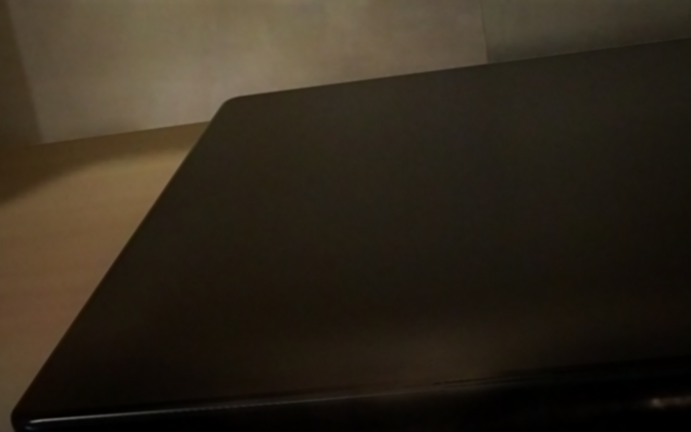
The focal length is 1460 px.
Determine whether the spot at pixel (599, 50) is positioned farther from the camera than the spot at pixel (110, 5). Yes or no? No
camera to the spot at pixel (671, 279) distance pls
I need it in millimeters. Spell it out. Three hundred four millimetres
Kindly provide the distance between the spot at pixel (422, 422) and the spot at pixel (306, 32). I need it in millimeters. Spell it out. Two hundred ninety-one millimetres
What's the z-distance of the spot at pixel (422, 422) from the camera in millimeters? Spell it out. Two hundred eighty-four millimetres
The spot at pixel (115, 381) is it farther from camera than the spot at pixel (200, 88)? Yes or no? No
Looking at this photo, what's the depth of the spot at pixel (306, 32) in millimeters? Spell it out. Five hundred fifty-two millimetres
